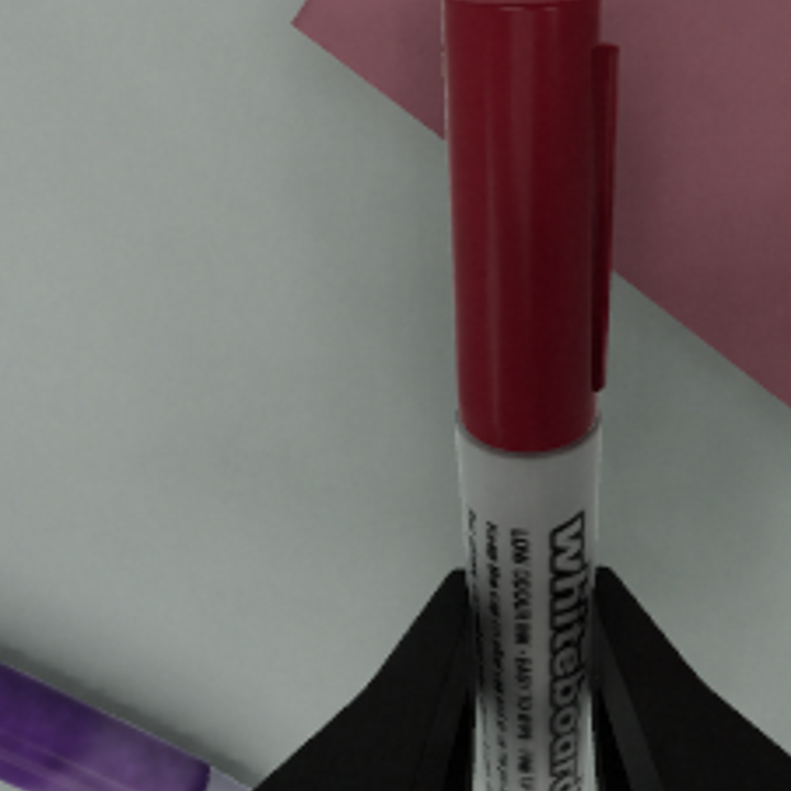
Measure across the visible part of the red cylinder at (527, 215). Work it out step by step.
True size ~ 1.5 cm
Opposite edges: (448, 215), (611, 215)
Size in the image = 611 - 448 = 163 px
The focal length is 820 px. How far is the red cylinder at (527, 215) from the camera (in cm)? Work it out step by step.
Depth = focal length * true size / size in the image = 820 * 1.5 / 163 = 7.5 cm
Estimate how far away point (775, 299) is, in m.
0.107
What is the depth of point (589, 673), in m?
0.110
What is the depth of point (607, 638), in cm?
8.8
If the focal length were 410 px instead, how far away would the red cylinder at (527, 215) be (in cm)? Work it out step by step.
Depth = focal length * true size / size in the image = 410 * 1.5 / 163 = 3.8 cm
